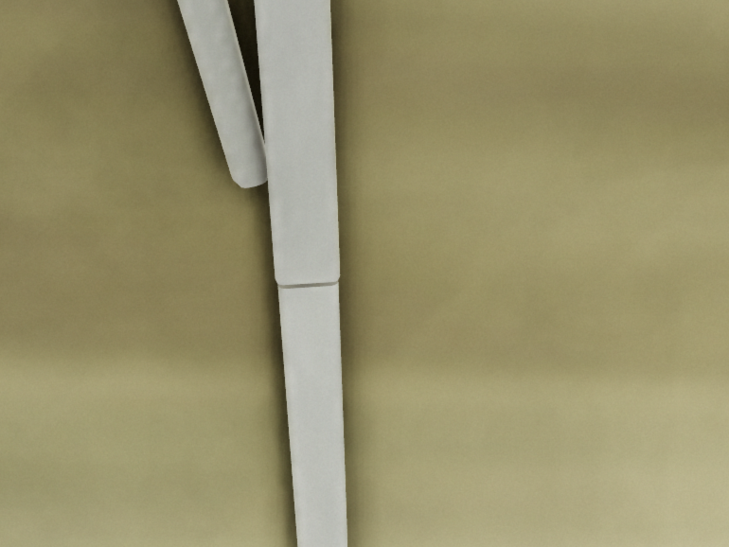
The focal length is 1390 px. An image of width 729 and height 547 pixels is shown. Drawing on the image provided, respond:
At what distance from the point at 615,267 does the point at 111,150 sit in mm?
51

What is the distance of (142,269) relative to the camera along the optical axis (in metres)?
0.14

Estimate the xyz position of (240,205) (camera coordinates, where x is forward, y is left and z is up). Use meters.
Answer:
(0.135, 0.012, 0.007)

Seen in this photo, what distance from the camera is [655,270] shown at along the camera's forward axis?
0.14 metres

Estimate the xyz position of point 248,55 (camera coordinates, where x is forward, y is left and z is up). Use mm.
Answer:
(128, 11, 20)

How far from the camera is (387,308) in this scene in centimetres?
14.1

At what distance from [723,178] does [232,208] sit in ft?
0.16

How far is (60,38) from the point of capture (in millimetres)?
126

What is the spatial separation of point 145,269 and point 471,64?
3.8 centimetres

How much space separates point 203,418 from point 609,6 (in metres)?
0.06

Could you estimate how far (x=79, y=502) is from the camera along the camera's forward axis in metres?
0.15

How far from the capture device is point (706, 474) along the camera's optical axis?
15.3 centimetres

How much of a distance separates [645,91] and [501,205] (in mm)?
18

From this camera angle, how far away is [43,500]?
0.15 metres

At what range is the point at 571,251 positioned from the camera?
14.0 cm

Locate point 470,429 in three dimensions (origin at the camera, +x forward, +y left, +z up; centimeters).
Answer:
(14.8, -1.1, -1.7)

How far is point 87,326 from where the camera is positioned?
0.14 meters
